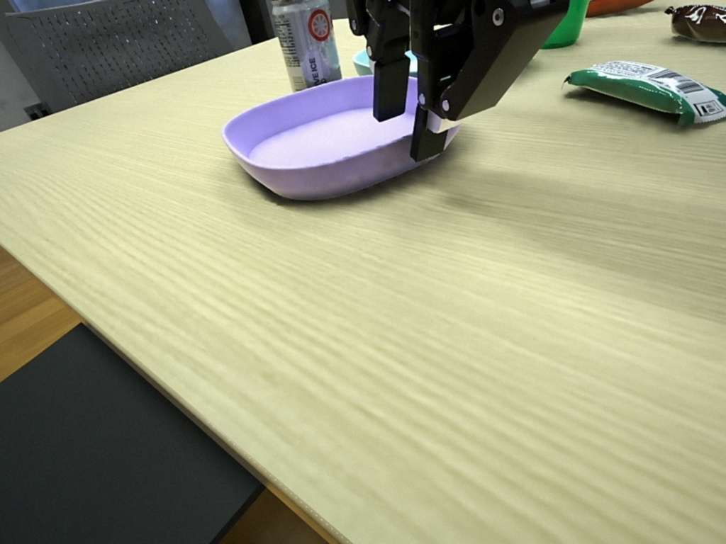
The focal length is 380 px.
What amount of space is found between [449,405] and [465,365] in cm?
1.9

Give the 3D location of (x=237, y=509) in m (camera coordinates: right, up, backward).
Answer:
(-0.118, -0.224, -0.359)

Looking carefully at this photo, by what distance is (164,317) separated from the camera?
0.199m

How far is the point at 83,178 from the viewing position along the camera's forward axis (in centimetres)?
37.8

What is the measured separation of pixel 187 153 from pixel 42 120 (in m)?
0.432

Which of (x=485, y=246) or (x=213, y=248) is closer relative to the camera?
(x=485, y=246)

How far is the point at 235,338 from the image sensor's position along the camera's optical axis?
7.07 inches

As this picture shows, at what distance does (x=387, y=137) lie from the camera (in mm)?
325

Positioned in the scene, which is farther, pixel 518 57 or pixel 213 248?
pixel 213 248

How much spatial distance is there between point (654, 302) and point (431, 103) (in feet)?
0.441

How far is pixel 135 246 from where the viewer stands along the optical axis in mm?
260

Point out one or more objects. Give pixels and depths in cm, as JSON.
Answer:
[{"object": "green snack bar", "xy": [646, 83], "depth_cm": 28.1}, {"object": "grey chair", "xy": [199, 8], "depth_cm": 95.9}]

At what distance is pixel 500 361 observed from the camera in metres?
0.148

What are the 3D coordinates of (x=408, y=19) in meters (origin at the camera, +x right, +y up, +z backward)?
(0.024, 0.135, -0.204)

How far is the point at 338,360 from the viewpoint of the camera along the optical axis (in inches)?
6.32

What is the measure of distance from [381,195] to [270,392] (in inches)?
6.16

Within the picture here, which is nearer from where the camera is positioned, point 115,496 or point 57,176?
point 57,176

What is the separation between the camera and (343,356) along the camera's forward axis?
16.1 centimetres
